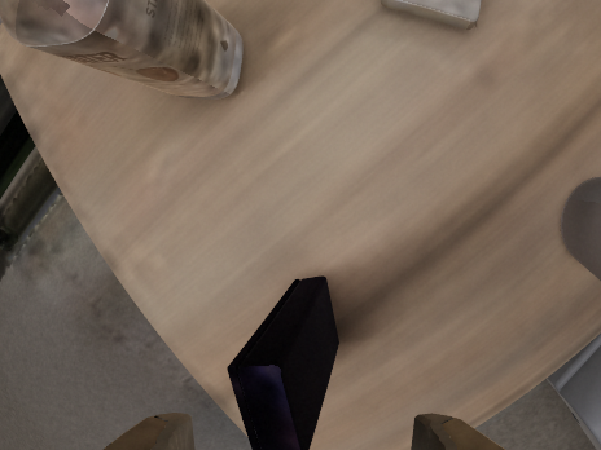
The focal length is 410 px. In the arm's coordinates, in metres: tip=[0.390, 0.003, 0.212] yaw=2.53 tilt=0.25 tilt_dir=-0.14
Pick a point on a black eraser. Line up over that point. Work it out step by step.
Black eraser: pixel (306, 335)
Where the gripper would land: (348, 291)
Error right in the picture ≈ -0.015 m
Error up in the picture ≈ 0.003 m
Picture right, in the arm's axes = (cos(yaw), sin(yaw)) = (cos(2.53), sin(2.53)) = (-0.819, 0.574)
Picture up, in the arm's axes = (-sin(yaw), cos(yaw)) = (-0.574, -0.819)
Move = error right · picture right + error up · picture up = -0.015 · (-0.819, 0.574) + 0.003 · (-0.574, -0.819) = (0.011, -0.011) m
Goal = tip + move = (0.390, 0.003) + (0.011, -0.011) = (0.401, -0.008) m
Length of the move = √(0.011² + (-0.011)²) = 0.016 m
Lined up already (within 0.02 m)? 0.016 < 0.02, so yes
